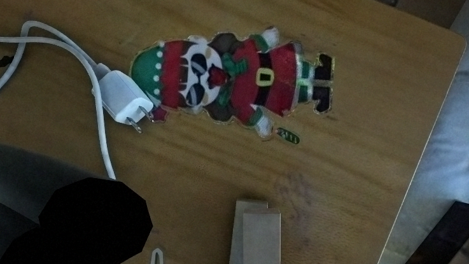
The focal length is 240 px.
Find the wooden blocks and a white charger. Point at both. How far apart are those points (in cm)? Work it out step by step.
Wooden blocks: pixel (260, 244), depth ≈ 15.4 cm
White charger: pixel (123, 105), depth ≈ 17.0 cm
Gap in the image plane ≈ 13.5 cm
Depth gap = 17.0 - 15.4 = 1.6 cm
Total distance = √(gap in the image plane² + depth gap²) = √(13.5² + 1.6²) = 13.6 cm
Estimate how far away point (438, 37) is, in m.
0.199
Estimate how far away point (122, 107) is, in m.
0.170
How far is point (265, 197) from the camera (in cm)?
19.8
